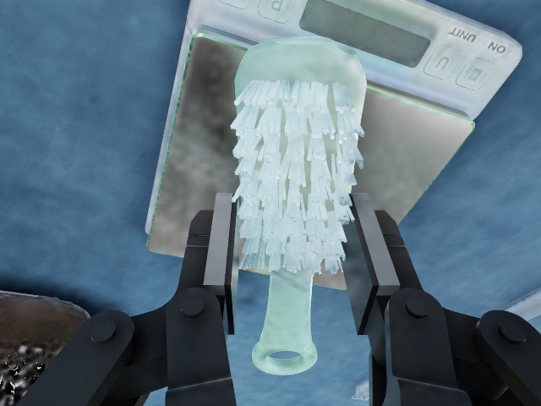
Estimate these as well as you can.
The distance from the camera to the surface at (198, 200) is 15.5 cm.
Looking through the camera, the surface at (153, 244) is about 17.1 cm away.
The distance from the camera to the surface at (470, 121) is 13.7 cm.
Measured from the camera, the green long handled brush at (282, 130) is 10.8 cm away.
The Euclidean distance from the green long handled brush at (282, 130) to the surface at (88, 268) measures 15.0 cm.
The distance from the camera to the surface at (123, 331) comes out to 8.3 cm.
